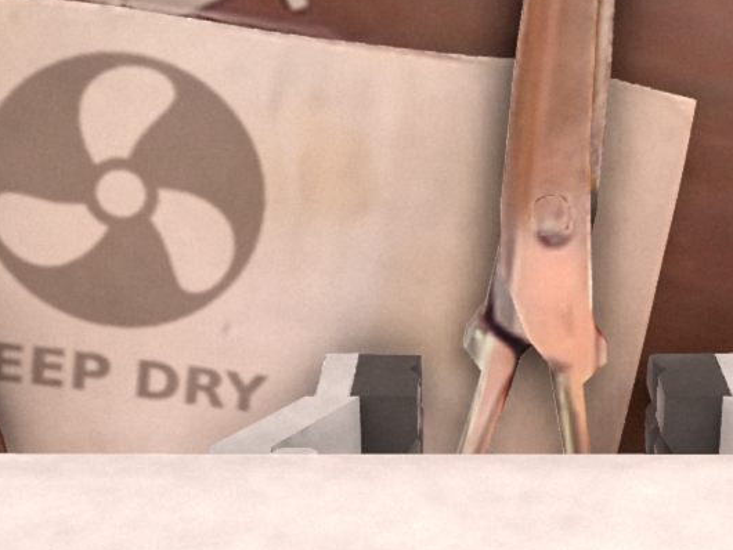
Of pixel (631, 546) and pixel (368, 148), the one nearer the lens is pixel (631, 546).
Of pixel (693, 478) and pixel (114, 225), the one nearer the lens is pixel (693, 478).
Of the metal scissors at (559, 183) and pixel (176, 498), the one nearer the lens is pixel (176, 498).
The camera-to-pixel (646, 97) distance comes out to 180 millimeters.
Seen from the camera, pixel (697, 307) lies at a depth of 194 millimeters.
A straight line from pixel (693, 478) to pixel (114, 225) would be 99 millimeters long.
